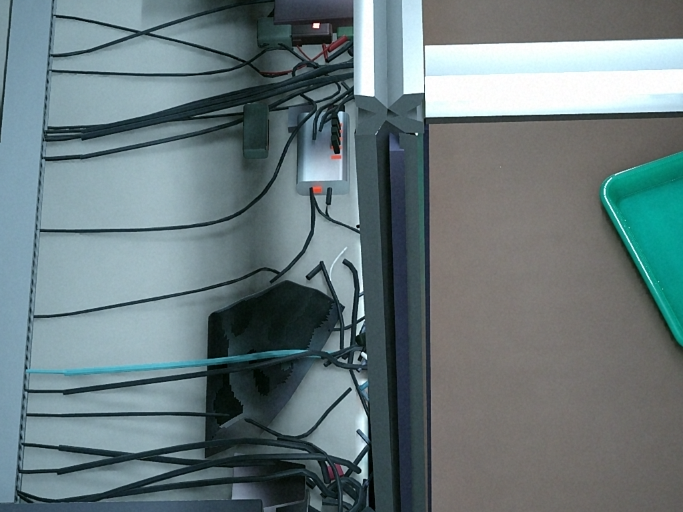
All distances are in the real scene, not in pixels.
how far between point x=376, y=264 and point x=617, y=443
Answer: Approximately 3.6 feet.
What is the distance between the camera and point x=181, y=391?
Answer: Approximately 8.3 feet.
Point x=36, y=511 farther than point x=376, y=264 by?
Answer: Approximately 3.1 feet.
